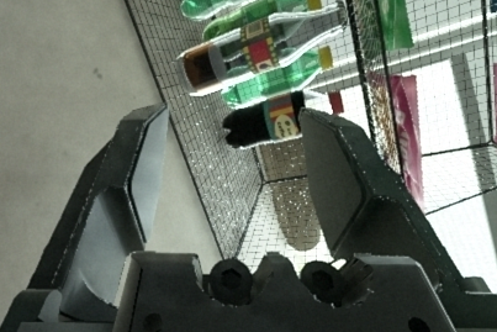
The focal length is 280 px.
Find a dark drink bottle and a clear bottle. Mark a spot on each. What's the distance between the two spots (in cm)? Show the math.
Dark drink bottle: at (279, 126), depth ≈ 37.5 cm
Clear bottle: at (258, 49), depth ≈ 28.1 cm
Gap in the image plane ≈ 7.5 cm
Depth gap = 37.5 − 28.1 = 9.4 cm
Distance = √(gap in the image plane² + depth gap²) = √(7.5² + 9.4²) = 12.0 cm
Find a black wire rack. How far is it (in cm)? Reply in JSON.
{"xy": [495, 145], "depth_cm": 41.0}
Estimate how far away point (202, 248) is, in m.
0.308
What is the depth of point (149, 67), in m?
0.275
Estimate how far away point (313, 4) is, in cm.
36.3
